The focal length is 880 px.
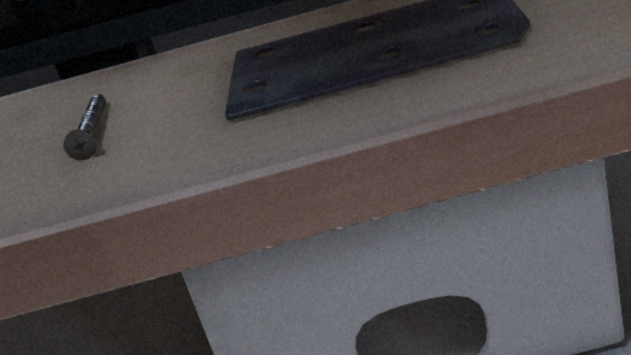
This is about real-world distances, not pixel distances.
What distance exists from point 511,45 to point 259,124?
0.171 feet

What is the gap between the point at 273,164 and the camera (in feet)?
0.51

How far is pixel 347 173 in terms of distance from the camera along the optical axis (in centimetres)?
15.6

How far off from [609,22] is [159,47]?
56.6cm

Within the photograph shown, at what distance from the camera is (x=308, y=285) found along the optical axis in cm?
17.0

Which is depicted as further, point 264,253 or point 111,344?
point 111,344

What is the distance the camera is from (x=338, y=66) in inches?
7.16

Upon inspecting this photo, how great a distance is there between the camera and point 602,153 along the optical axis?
0.16m

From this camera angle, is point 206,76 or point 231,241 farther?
point 206,76

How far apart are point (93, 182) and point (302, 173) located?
0.138 feet

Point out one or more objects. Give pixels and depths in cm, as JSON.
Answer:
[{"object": "screw", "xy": [75, 140], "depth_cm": 17.6}]

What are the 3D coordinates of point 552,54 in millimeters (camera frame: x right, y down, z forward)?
(45, -23, 166)

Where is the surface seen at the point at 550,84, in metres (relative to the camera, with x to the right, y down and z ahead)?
(0.042, -0.016, 0.155)

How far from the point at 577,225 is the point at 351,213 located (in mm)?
45

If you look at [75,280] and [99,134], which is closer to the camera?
[75,280]

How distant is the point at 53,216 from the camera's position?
16.0 centimetres

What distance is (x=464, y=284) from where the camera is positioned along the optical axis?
17.3 cm

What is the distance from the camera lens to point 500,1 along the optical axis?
0.625ft
